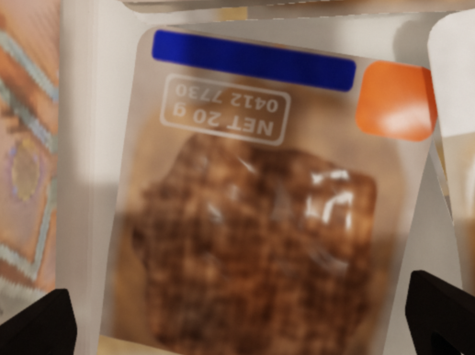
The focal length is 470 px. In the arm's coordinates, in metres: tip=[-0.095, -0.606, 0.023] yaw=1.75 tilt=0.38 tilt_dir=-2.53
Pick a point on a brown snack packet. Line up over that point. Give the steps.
Brown snack packet: pixel (211, 229)
Where the gripper would land: (248, 282)
Error right in the picture ≈ -0.009 m
Error up in the picture ≈ 0.015 m
Picture right, in the arm's axes = (cos(yaw), sin(yaw)) = (cos(1.75), sin(1.75)) = (-0.178, 0.984)
Picture up, in the arm's axes = (-sin(yaw), cos(yaw)) = (-0.984, -0.178)
Move = error right × picture right + error up × picture up = -0.009 × (-0.178, 0.984) + 0.015 × (-0.984, -0.178) = (-0.013, -0.012) m
Target = tip + move = (-0.095, -0.606) + (-0.013, -0.012) = (-0.108, -0.618) m
Length of the move = √((-0.013)² + (-0.012)²) = 0.018 m
Already lined up (within 0.02 m)? 0.018 < 0.02, so yes
